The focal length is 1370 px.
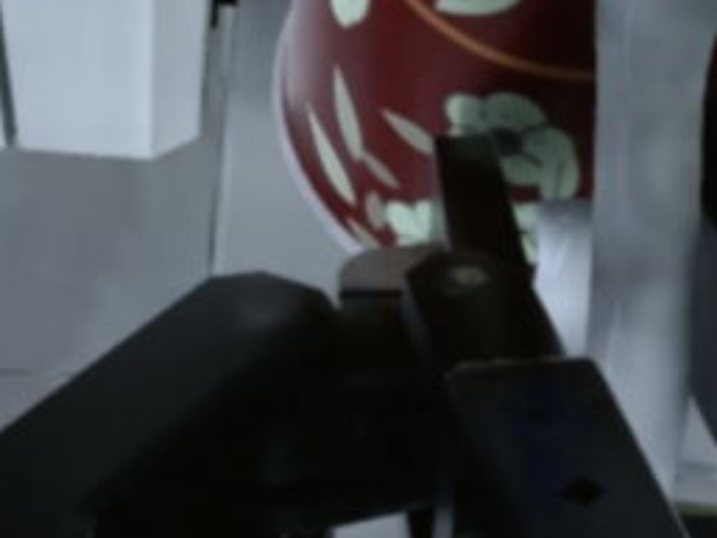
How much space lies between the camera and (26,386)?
3.996ft

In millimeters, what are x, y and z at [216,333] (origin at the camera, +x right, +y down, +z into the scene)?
(-12, 5, 116)

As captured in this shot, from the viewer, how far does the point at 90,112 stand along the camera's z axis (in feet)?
1.023

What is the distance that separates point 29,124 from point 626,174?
0.202 m

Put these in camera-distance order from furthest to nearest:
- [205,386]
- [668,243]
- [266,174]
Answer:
1. [266,174]
2. [668,243]
3. [205,386]

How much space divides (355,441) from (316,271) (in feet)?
1.061

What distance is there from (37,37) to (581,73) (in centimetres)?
16.4

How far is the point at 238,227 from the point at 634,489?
0.351 metres

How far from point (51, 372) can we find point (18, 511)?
1164 mm

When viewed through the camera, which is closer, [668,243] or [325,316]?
[325,316]

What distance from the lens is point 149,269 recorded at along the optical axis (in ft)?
4.238

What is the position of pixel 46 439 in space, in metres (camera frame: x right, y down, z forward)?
(-0.023, 0.012, 0.102)

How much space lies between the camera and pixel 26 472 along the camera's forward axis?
0.320 ft

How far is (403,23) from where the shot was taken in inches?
6.47

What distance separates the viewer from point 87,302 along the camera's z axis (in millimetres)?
1266

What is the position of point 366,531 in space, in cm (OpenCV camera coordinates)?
(0.8, 22.7, 119.4)

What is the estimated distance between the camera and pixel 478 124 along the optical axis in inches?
6.68

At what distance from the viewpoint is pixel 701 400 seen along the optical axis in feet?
0.495

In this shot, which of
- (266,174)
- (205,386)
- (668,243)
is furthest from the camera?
(266,174)

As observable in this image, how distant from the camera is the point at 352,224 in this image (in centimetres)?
20.7
